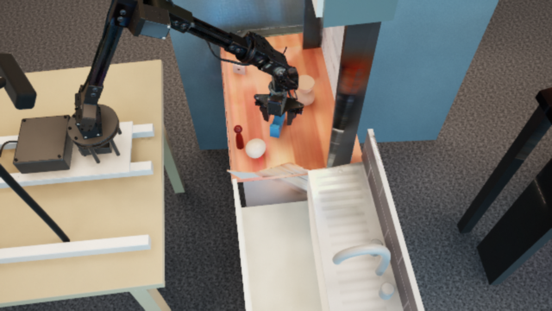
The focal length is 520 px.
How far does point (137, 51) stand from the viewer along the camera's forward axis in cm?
193.6

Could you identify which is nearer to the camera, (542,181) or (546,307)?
(542,181)

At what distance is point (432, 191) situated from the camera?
5.280 ft

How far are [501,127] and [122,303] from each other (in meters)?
1.318

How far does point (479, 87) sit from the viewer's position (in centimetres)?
182.2

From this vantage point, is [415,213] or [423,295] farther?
[415,213]

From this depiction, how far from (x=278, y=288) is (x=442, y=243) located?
0.677 meters

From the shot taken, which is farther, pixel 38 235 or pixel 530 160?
pixel 530 160

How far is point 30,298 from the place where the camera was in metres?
0.885

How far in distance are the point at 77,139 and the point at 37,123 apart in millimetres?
119

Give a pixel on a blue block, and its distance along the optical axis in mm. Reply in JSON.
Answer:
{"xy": [277, 122], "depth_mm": 1084}

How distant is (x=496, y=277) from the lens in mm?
1404

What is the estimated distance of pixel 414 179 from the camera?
1.633m

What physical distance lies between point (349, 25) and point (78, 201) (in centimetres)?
60.9

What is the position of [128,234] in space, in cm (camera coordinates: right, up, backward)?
(-26.9, -14.4, -94.4)

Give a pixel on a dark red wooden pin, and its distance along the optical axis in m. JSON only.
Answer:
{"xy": [239, 146], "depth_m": 1.062}

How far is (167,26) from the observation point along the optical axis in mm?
741

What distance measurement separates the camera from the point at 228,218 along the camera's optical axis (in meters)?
1.570

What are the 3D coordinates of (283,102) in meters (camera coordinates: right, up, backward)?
(0.014, 0.102, -0.994)

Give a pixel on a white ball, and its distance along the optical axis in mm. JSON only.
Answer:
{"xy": [256, 147], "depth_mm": 1030}
